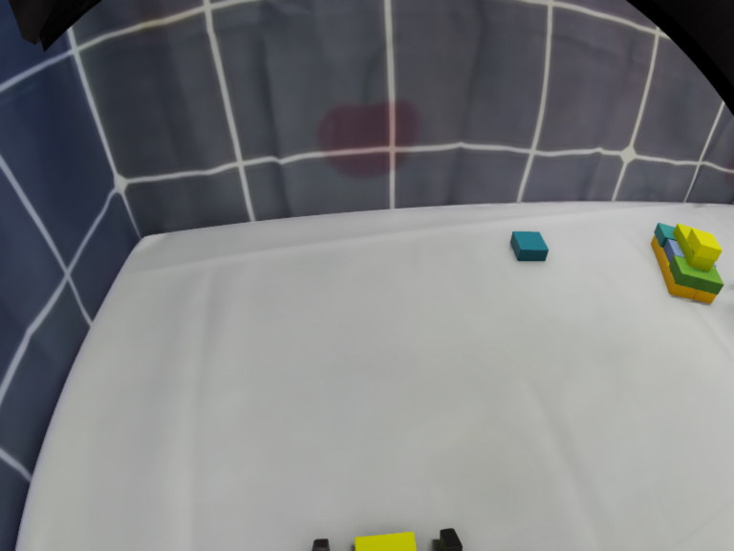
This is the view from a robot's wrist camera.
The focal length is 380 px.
1. The spot at (515, 242) — depth? Measure in m.
0.346m
2. The yellow square block at pixel (705, 250) — depth? Measure in m.
0.266m
3. distance the green block at pixel (690, 278) and the spot at (680, 283)
Measure in m.
0.012m
